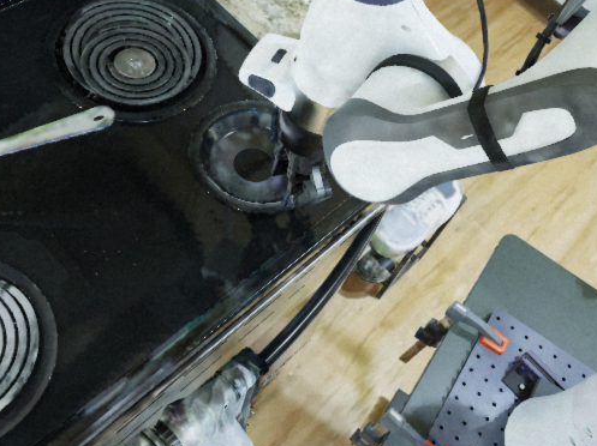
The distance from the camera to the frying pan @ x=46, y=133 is 0.8 meters.
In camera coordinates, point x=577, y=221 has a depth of 2.2 meters.
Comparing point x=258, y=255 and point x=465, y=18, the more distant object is point x=465, y=18.
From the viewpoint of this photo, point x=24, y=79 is 0.9 meters away.
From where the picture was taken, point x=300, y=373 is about 1.8 meters away.
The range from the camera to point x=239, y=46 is 1.1 meters.
